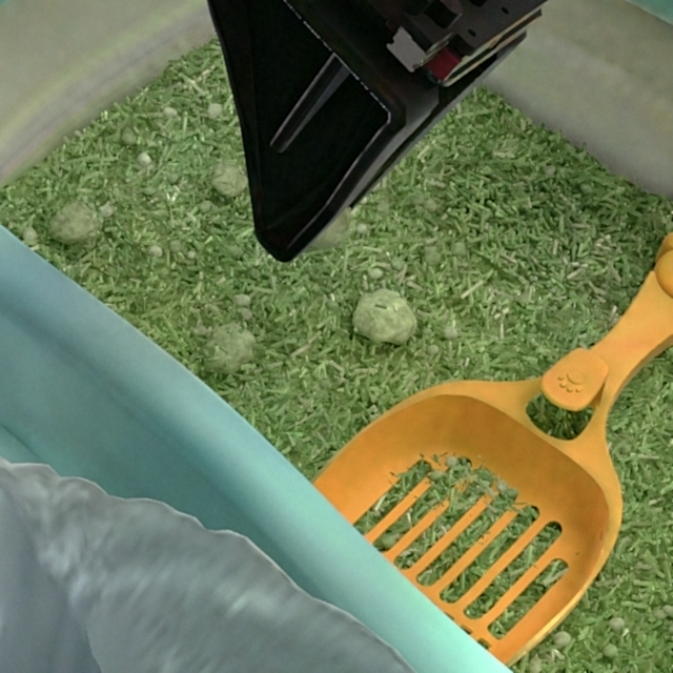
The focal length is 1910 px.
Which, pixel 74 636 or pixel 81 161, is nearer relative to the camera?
pixel 74 636

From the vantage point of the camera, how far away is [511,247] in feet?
2.623

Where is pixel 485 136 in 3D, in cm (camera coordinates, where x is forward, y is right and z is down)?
(83.5, 6.5, -8.8)

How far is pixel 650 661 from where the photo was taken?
696 mm

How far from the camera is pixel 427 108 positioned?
484 mm

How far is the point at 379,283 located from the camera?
787 mm

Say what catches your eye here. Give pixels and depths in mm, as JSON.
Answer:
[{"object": "yellow-orange litter scoop", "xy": [448, 415], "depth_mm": 733}]

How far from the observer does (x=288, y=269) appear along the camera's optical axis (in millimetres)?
792

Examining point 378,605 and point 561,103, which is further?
point 561,103

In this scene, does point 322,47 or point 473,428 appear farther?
point 473,428

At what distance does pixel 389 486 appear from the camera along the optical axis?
73.0 cm

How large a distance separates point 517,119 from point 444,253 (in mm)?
83

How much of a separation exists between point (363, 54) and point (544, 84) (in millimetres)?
369

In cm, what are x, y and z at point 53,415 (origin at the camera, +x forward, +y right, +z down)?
(61.8, -9.2, 2.6)

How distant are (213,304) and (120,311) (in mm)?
38

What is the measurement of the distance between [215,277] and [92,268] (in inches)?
2.00

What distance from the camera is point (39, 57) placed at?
802 mm

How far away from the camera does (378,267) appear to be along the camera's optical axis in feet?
2.600
